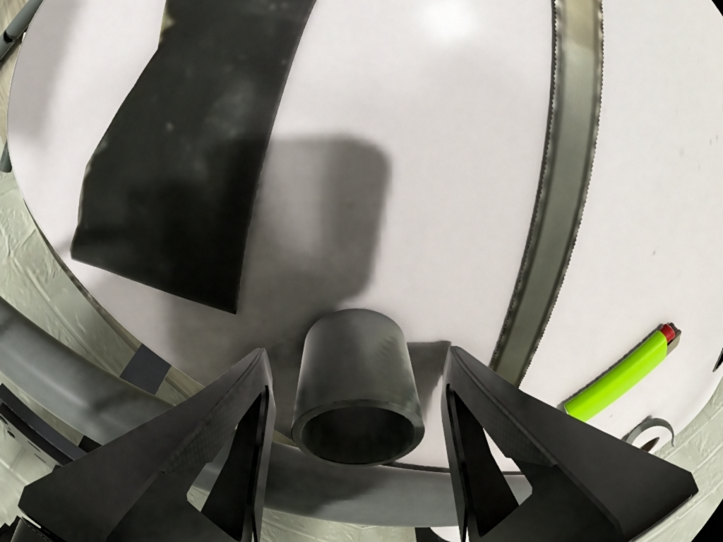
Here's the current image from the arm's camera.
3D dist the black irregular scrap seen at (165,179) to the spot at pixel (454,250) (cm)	8.3
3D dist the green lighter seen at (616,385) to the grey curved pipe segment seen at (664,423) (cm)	14.5
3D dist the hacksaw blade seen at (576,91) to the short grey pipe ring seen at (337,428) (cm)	12.0
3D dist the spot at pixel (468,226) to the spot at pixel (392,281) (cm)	2.7
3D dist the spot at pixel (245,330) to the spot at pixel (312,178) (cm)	5.4
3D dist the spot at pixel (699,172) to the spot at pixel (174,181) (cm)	19.5
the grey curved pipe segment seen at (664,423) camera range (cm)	14.7
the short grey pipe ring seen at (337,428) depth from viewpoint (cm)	8.6
